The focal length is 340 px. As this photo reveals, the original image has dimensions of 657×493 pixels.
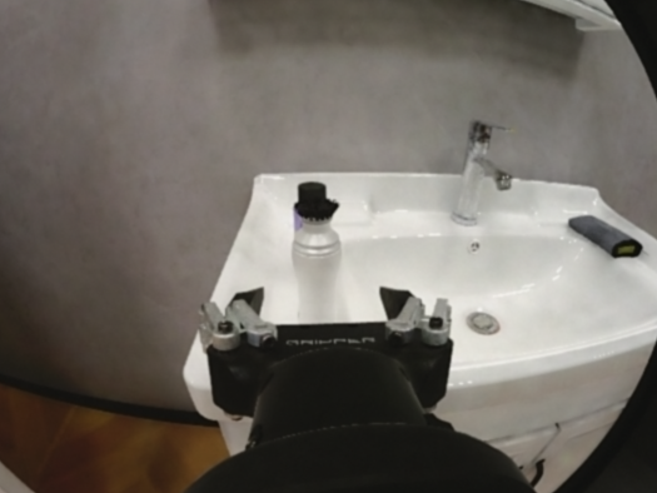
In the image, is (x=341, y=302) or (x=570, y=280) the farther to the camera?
(x=570, y=280)

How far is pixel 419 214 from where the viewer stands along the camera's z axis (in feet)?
2.071

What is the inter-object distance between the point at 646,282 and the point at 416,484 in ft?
2.159

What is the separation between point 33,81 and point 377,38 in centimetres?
74.5

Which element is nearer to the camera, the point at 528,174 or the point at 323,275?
the point at 323,275

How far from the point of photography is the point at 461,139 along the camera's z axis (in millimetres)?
629

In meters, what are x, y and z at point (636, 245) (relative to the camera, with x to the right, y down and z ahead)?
(0.614, -0.003, 0.487)

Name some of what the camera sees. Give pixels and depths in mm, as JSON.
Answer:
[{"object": "tap lever", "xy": [473, 129], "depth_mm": 524}, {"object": "white bottle", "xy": [312, 262], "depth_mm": 260}, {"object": "gray cloth", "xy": [606, 242], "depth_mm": 501}]

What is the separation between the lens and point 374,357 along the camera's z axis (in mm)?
94

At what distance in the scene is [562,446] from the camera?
13.41 inches

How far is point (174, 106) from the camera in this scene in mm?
568

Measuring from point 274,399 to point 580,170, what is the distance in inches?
34.93

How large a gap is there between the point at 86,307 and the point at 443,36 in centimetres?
107.8

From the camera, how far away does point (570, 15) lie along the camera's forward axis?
49.1 cm

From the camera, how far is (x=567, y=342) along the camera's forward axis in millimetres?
447

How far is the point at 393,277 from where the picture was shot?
581 mm

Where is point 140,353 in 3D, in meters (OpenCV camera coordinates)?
(-0.542, 0.313, 0.854)

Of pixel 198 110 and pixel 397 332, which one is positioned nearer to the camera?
pixel 397 332
